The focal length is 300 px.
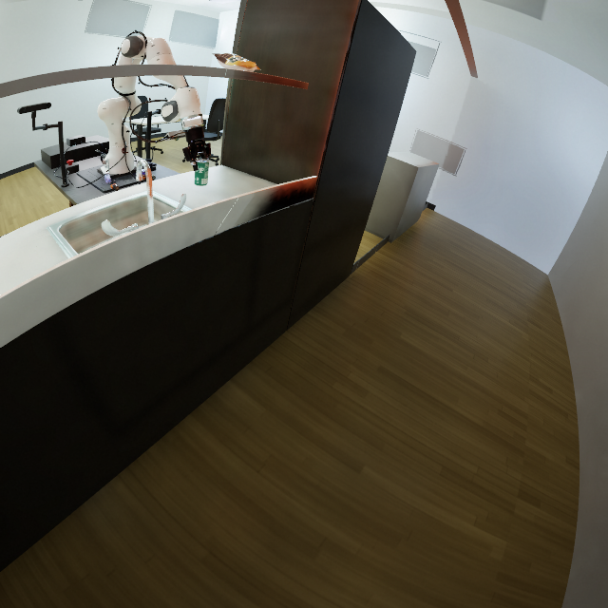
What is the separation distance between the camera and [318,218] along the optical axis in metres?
1.469

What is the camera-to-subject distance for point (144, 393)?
952mm

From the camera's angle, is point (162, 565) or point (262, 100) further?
point (262, 100)

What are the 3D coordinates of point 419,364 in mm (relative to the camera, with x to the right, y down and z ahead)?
(750, 392, 1852)

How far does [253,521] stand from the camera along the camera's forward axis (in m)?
0.987

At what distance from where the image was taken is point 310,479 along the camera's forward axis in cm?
117.8

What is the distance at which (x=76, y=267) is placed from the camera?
0.539m

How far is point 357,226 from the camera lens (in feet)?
6.734

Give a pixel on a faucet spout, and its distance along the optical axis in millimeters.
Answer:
(148, 170), 683 millimeters

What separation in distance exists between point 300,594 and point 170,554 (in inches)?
20.25

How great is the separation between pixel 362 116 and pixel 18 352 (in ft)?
5.319

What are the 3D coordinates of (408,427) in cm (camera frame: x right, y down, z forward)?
(55.5, 66.2, 146.5)

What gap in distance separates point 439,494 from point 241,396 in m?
1.109

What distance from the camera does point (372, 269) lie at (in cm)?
267.0

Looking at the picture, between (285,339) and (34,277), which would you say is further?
(285,339)

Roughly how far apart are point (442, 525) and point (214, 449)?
1.119 metres

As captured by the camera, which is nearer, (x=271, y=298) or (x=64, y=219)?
(x=64, y=219)

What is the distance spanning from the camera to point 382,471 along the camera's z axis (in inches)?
49.26
